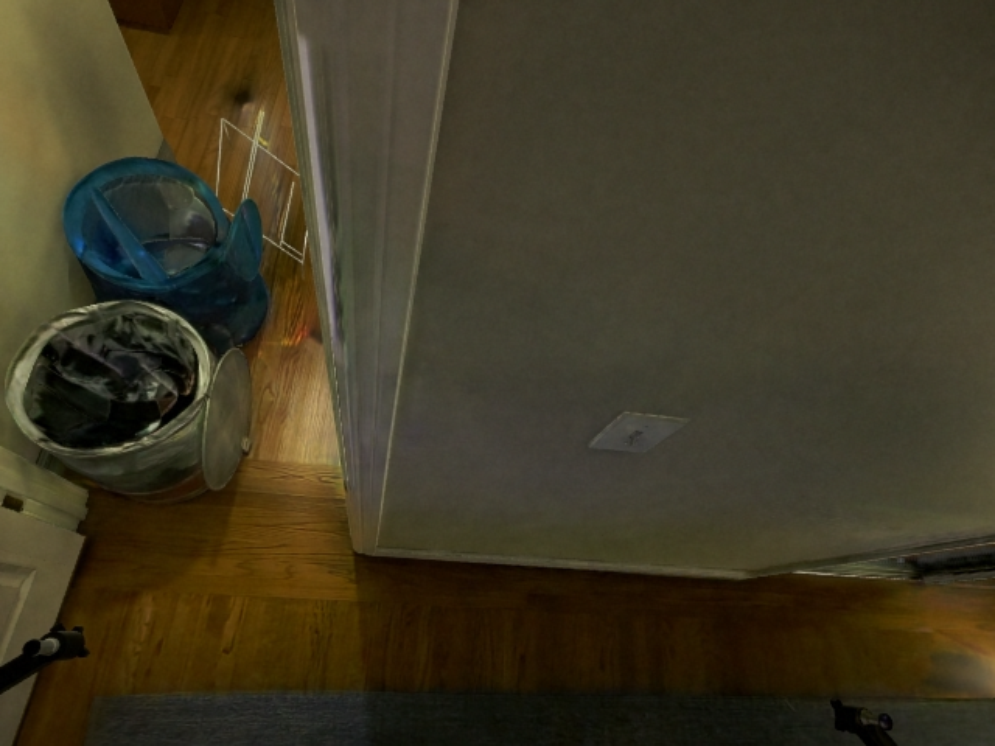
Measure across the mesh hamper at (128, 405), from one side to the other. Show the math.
Physical size ≈ 46.8 cm
Opposite edges: (88, 477), (179, 315)
Apparent size = √((179 - 88)² + (477 - 315)²) = 186 px
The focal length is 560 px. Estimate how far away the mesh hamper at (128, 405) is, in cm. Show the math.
Depth = focal length × physical size / apparent size = 560 × 46.8 / 186 = 140.9 cm
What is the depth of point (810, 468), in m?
0.806
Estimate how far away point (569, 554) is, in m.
1.704
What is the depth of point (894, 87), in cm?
26.0
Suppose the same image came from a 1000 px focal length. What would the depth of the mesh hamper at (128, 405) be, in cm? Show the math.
Depth = focal length × physical size / apparent size = 1000 × 46.8 / 186 = 251.6 cm
